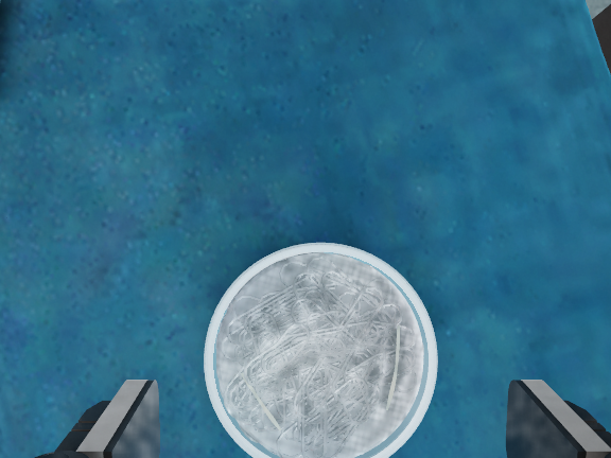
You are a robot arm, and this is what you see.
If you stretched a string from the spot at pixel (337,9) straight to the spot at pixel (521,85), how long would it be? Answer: 66 mm
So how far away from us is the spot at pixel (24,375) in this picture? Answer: 195 mm.
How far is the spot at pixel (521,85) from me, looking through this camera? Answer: The camera is 207 mm from the spot at pixel (521,85).
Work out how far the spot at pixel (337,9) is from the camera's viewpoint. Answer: Estimated at 206 mm.
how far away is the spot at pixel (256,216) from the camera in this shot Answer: Looks like 201 mm.
